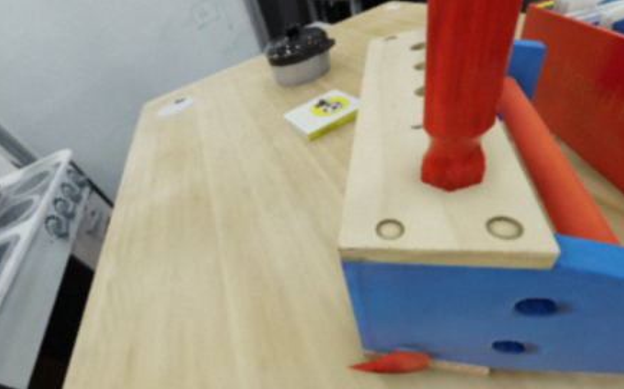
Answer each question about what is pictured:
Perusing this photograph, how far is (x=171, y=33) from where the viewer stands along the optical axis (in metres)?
1.11

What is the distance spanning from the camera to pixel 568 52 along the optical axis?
0.29 metres

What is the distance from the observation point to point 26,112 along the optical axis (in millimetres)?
953

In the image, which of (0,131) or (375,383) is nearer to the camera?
(375,383)

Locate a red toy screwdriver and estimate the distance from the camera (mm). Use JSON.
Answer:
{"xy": [468, 61], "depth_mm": 93}

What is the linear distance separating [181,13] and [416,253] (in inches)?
52.21

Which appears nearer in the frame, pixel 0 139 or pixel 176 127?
pixel 176 127

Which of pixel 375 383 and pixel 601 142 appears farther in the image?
pixel 601 142

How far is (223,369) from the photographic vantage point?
20.2 centimetres

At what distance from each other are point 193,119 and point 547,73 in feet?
1.81

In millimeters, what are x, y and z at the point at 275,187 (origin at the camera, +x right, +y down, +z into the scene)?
(-49, -7, 358)

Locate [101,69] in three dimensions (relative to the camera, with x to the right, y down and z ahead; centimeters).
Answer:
(-77.8, -45.1, 102.9)

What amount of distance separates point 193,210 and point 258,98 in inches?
12.46

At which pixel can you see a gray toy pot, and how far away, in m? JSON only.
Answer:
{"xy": [314, 58], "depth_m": 0.560}

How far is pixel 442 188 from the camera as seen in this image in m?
0.13

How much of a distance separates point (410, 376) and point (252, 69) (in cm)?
74.1

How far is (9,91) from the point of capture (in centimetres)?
90.9

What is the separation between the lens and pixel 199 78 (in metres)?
1.23

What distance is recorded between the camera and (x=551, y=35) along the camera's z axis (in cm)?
30.7
